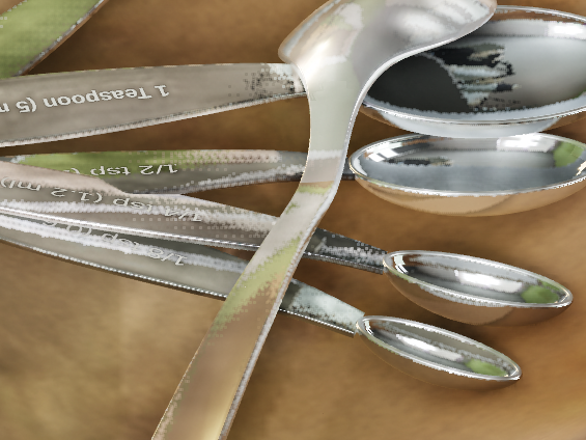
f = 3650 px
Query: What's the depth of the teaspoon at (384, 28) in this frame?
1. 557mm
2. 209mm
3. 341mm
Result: 1
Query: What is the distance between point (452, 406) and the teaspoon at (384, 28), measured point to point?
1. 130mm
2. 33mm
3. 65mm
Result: 3
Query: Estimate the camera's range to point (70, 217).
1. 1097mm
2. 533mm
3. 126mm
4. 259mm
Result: 2
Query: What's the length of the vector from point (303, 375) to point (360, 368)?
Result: 8mm.
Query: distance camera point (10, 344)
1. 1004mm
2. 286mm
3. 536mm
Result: 3
